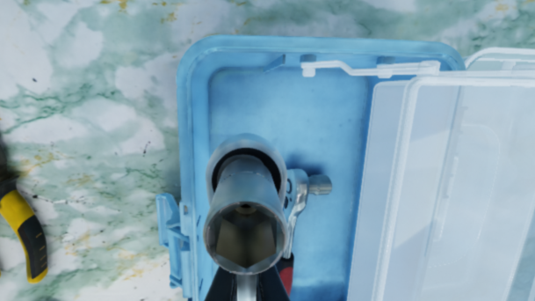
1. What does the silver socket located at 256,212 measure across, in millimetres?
Around 16 mm.
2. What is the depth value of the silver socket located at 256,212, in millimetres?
Around 52 mm.
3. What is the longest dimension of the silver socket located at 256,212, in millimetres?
Around 26 mm.
